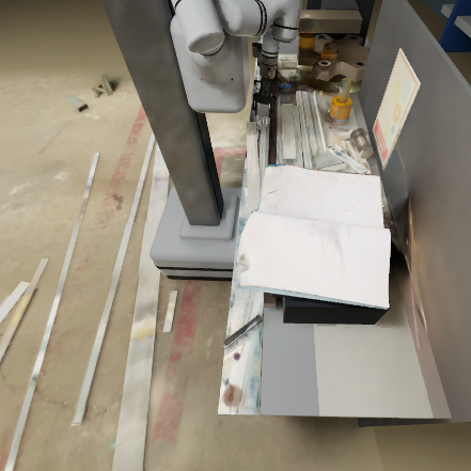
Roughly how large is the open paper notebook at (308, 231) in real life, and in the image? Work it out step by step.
Real span ≈ 33.0 cm
Edge pixels: (245, 223), (390, 243)
Span in pixels = √((390 − 245)² + (243 − 223)²) = 146 px
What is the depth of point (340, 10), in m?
1.292
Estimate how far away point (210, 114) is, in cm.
259.1
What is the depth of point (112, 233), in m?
1.832
